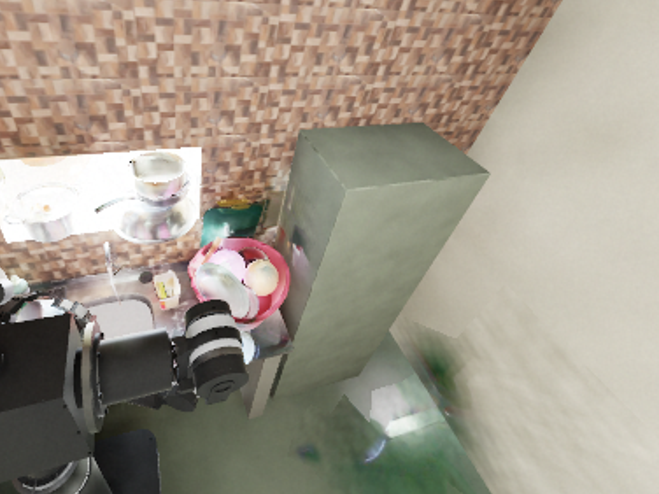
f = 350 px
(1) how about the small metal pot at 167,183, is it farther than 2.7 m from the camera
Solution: No.
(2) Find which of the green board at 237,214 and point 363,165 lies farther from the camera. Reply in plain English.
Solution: The green board at 237,214 lies farther out.
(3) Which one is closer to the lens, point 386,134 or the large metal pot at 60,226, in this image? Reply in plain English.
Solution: It looks like the large metal pot at 60,226 is nearer.
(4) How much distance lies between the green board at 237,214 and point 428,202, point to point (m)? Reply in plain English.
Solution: It's about 0.80 m.
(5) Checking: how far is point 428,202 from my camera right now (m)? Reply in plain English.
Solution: I'd say 1.45 m.
